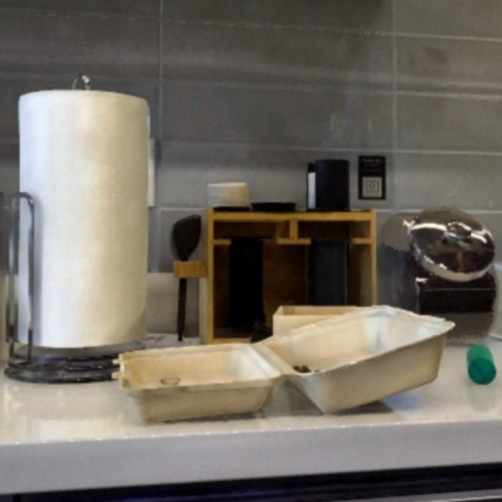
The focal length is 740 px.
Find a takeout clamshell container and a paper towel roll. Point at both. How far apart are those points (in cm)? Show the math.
Takeout clamshell container: pixel (212, 375), depth: about 81.7 cm
Paper towel roll: pixel (85, 132), depth: about 81.9 cm
Gap in the image plane: about 30.2 cm
Depth gap = 81.9 - 81.7 = 0.2 cm
Total distance = sqrt(gap in the image plane^2 + depth gap^2) = sqrt(30.2^2 + 0.2^2) = 30.2 cm
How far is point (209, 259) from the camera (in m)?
1.068
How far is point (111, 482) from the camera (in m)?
0.580
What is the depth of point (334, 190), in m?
1.139
